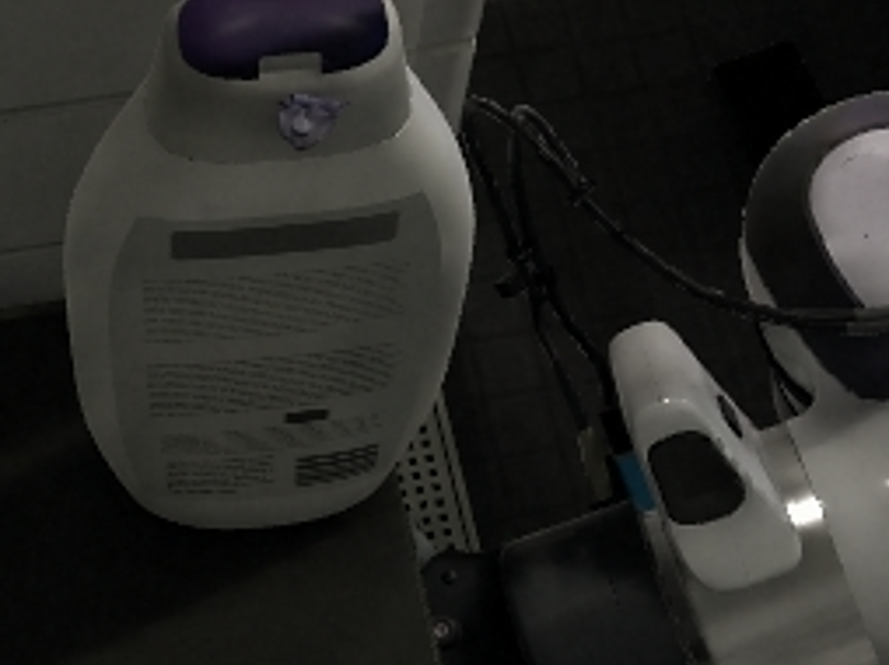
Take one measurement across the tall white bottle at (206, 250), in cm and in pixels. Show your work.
Physical span ≈ 10.1 cm
Opposite edges: (63, 250), (471, 250)
Apparent span = 471 - 63 = 408 px
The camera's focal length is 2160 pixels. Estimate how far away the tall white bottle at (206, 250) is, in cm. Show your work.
Depth = focal length × physical span / apparent span = 2160 × 10.1 / 408 = 53.5 cm
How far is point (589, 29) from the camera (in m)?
1.832
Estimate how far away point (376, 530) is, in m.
0.653
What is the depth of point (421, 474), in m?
1.667
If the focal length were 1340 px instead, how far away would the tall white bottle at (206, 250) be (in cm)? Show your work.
Depth = focal length × physical span / apparent span = 1340 × 10.1 / 408 = 33.2 cm
